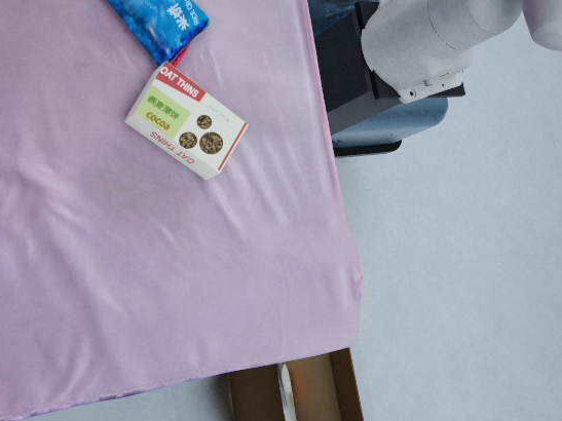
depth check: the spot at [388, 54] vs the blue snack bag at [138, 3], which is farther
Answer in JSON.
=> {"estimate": "spot at [388, 54]"}
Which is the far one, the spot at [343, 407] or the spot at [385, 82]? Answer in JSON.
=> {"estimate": "spot at [343, 407]"}
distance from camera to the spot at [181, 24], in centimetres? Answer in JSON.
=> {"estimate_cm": 102.3}
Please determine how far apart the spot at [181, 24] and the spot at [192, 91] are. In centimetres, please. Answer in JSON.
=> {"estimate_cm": 10.3}
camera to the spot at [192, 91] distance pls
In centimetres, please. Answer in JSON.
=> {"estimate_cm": 100.2}
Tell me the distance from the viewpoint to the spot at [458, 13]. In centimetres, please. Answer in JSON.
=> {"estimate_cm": 108.9}
